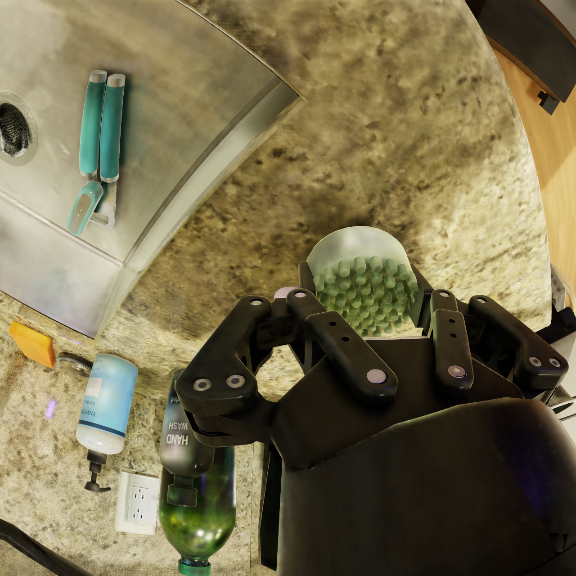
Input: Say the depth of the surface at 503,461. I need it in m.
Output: 0.029
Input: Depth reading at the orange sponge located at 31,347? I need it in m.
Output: 0.299
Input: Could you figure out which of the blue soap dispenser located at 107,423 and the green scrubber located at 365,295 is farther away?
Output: blue soap dispenser
